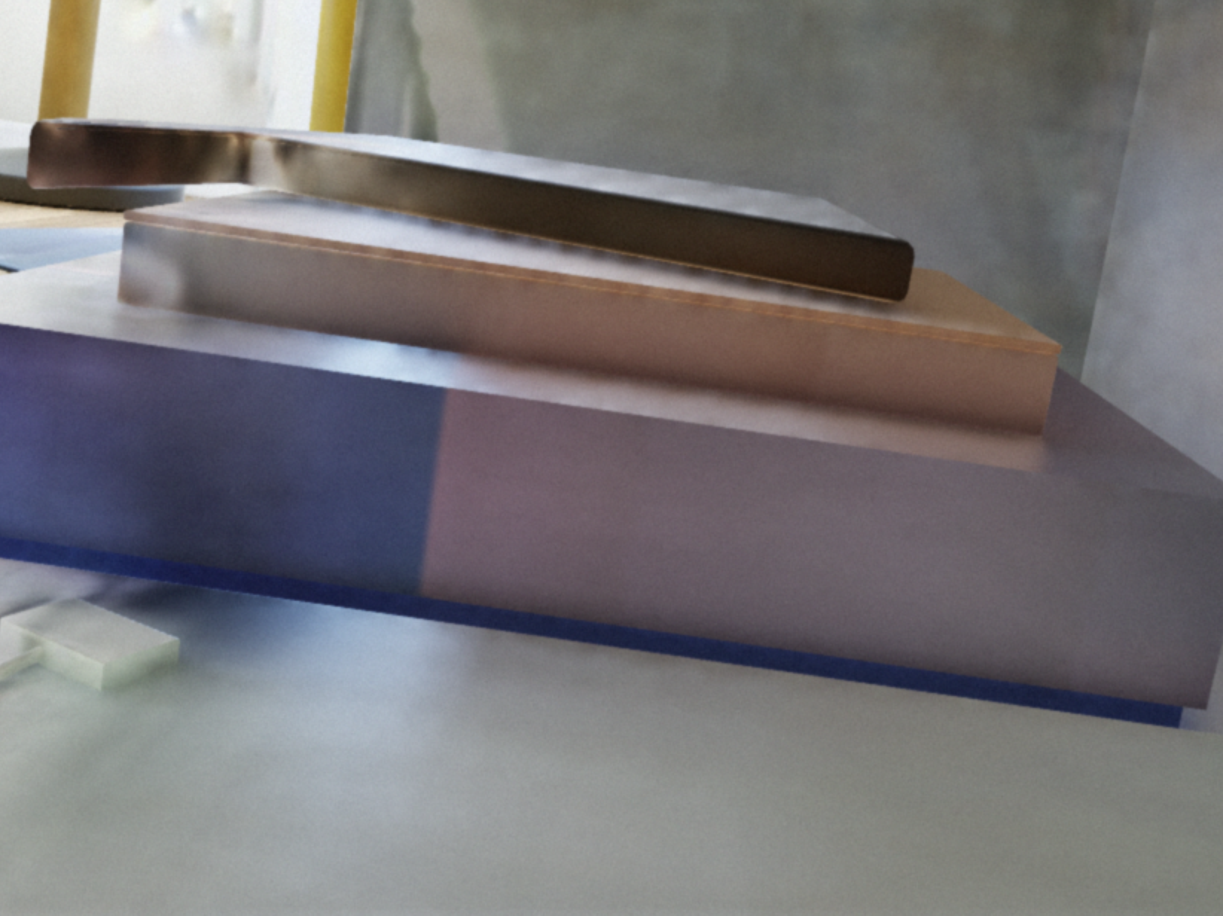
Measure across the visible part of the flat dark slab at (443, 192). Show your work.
True size ≈ 18.6 cm
Endpoints: (29, 138), (914, 255)
Size in the image = sqrt((914 - 29)^2 + (255 - 138)^2) = 893 px
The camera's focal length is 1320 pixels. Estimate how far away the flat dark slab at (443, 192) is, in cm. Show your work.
Distance = focal length * true size / size in the image = 1320 * 18.6 / 893 = 27.5 cm
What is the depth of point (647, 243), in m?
0.306
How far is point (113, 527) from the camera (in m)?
0.250
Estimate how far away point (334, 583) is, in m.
0.251
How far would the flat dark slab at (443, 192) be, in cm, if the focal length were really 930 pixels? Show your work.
Distance = focal length * true size / size in the image = 930 * 18.6 / 893 = 19.4 cm
